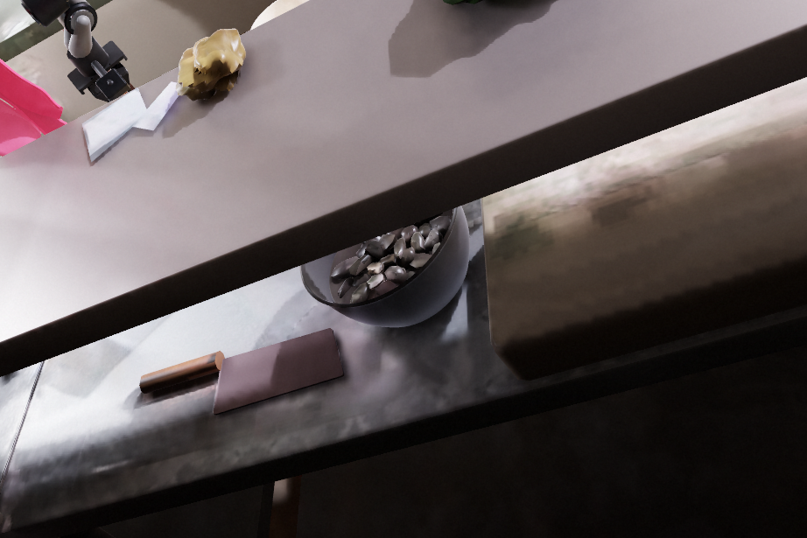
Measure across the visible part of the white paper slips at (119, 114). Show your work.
True size ≈ 8.4 cm
Opposite edges: (86, 143), (141, 96)
Size in the image = sqrt((141 - 86)^2 + (143 - 96)^2) = 72 px
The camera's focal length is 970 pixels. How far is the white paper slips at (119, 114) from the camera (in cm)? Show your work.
Distance from the camera = focal length * true size / size in the image = 970 * 8.4 / 72 = 113.2 cm
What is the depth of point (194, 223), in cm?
87.8
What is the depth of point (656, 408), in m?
1.516
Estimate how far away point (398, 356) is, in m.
1.046
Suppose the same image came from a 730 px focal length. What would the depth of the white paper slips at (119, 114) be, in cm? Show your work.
Distance from the camera = focal length * true size / size in the image = 730 * 8.4 / 72 = 85.2 cm
